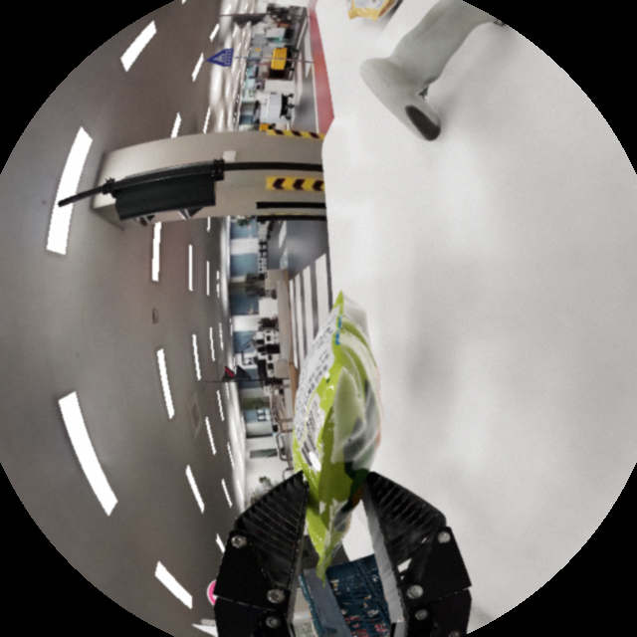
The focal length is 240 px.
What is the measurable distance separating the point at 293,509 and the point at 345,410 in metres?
0.06

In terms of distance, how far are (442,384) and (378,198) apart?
246 mm

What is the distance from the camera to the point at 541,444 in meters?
0.10

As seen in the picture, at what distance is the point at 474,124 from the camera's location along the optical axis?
12.1cm

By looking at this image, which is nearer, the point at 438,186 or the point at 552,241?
the point at 552,241

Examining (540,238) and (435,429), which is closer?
(540,238)

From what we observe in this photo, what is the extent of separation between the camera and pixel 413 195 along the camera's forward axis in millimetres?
222

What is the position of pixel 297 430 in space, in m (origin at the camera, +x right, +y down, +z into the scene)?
(-0.010, 0.052, 0.104)

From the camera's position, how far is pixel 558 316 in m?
0.09

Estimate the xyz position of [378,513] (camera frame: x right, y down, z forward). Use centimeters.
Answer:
(2.5, 8.0, 7.4)

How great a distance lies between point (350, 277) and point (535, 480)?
15.17 inches

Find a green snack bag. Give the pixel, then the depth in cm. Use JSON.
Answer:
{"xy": [339, 408], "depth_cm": 6.4}

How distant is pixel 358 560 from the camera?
233 mm

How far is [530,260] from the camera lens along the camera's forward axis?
0.362ft

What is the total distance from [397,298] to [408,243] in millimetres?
68

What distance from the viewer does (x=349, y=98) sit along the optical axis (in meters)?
0.31

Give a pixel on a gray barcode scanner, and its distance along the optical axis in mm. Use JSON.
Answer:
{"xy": [394, 92], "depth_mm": 121}

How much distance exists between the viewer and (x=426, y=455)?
22.4cm

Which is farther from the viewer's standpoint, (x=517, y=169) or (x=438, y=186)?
(x=438, y=186)
